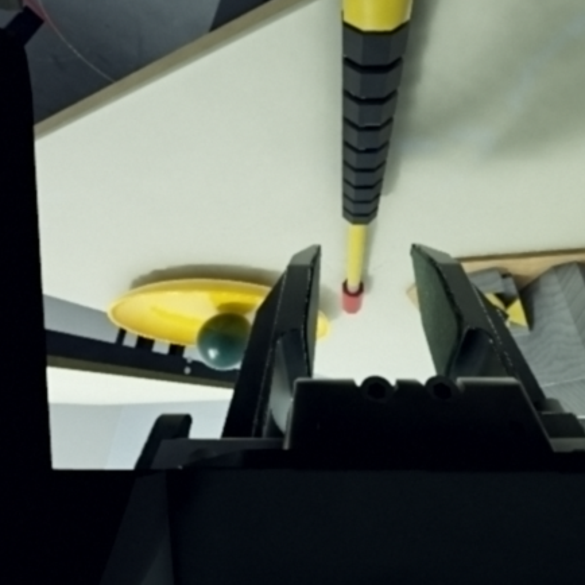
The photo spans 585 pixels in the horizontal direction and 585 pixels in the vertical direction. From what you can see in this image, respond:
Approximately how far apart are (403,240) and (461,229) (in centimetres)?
3.6

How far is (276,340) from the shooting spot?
0.077 metres

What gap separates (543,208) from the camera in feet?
0.492

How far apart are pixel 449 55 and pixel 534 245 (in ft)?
0.525

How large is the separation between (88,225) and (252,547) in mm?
229

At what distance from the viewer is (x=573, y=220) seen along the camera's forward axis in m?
0.157

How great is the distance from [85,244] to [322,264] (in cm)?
16.0

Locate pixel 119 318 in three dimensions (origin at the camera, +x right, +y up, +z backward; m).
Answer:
(-0.153, -0.013, -0.328)

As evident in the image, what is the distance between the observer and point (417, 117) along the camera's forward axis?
0.353ft

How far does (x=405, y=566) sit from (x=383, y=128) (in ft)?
0.358

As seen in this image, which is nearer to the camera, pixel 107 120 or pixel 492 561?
pixel 492 561

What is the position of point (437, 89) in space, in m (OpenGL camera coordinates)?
(0.053, 0.075, -0.096)

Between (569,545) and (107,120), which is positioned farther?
(107,120)

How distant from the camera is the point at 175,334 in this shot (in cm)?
40.0

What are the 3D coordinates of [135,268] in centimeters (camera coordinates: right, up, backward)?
(-11.4, 2.7, -26.4)

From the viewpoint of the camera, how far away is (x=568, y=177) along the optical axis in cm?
12.7

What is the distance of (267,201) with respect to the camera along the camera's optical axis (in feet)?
0.550

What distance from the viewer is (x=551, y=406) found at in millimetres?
58

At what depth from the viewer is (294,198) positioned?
16.3 cm

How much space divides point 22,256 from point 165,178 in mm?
160
